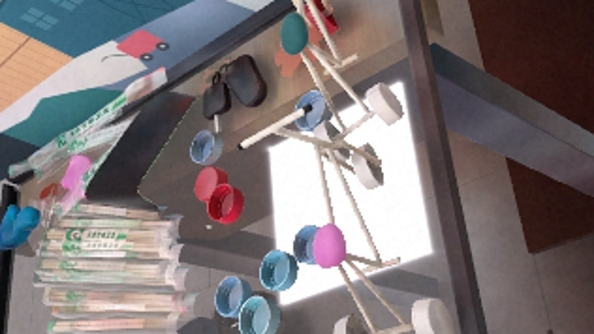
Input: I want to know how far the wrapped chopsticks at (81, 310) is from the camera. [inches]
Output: 30.0
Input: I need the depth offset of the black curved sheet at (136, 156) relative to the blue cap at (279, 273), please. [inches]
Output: 4.9
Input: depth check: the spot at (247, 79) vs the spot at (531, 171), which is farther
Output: spot at (531, 171)
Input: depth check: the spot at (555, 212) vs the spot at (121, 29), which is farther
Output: spot at (555, 212)
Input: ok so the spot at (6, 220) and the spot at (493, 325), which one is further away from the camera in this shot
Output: spot at (493, 325)
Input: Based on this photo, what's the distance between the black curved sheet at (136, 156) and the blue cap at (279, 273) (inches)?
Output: 8.1
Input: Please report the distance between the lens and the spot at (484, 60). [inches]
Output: 58.4
